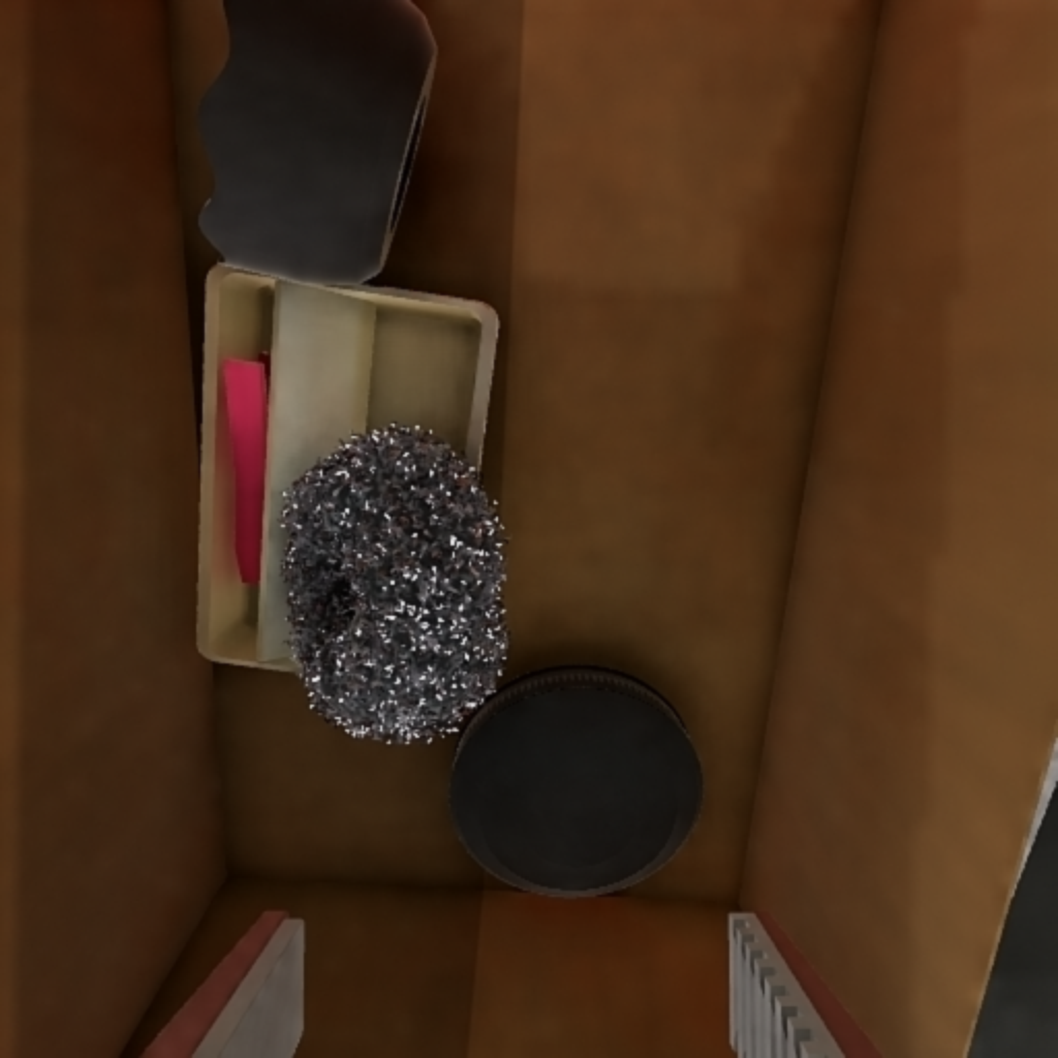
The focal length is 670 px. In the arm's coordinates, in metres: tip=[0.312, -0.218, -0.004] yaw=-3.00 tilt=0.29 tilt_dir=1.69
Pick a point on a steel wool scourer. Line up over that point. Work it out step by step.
Steel wool scourer: at (360, 577)
Where the gripper would land: (523, 709)
Error right in the picture ≈ -0.036 m
Error up in the picture ≈ 0.048 m
Picture right, in the arm's axes = (cos(yaw), sin(yaw)) = (cos(-3.00), sin(-3.00)) = (-0.990, -0.141)
Picture up, in the arm's axes = (-sin(yaw), cos(yaw)) = (0.141, -0.990)
Move = error right × picture right + error up × picture up = -0.036 × (-0.990, -0.141) + 0.048 × (0.141, -0.990) = (0.042, -0.042) m
Goal = tip + move = (0.312, -0.218) + (0.042, -0.042) = (0.354, -0.260) m
Length of the move = √(0.042² + (-0.042)²) = 0.059 m
Lined up before the move (within 0.02 m)? 0.059 ≥ 0.02, so no
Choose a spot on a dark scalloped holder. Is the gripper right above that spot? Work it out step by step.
Dark scalloped holder: at (317, 158)
Where the gripper would land: (523, 709)
Error right in the picture ≈ -0.038 m
Error up in the picture ≈ 0.131 m
Picture right, in the arm's axes = (cos(yaw), sin(yaw)) = (cos(-3.00), sin(-3.00)) = (-0.990, -0.141)
Picture up, in the arm's axes = (-sin(yaw), cos(yaw)) = (0.141, -0.990)
Move = error right × picture right + error up × picture up = -0.038 × (-0.990, -0.141) + 0.131 × (0.141, -0.990) = (0.056, -0.124) m
Goal = tip + move = (0.312, -0.218) + (0.056, -0.124) = (0.368, -0.342) m
Length of the move = √(0.056² + (-0.124)²) = 0.136 m
Lined up (within 0.02 m)? 0.136 ≥ 0.02, so no
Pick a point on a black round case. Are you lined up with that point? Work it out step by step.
Black round case: at (573, 784)
Where the gripper would land: (523, 709)
Error right in the picture ≈ 0.013 m
Error up in the picture ≈ -0.020 m
Picture right, in the arm's axes = (cos(yaw), sin(yaw)) = (cos(-3.00), sin(-3.00)) = (-0.990, -0.141)
Picture up, in the arm's axes = (-sin(yaw), cos(yaw)) = (0.141, -0.990)
Move = error right × picture right + error up × picture up = 0.013 × (-0.990, -0.141) + (-0.020) × (0.141, -0.990) = (-0.016, 0.018) m
Goal = tip + move = (0.312, -0.218) + (-0.016, 0.018) = (0.296, -0.200) m
Length of the move = √((-0.016)² + 0.018²) = 0.024 m
Lined up (within 0.02 m)? 0.024 ≥ 0.02, so no
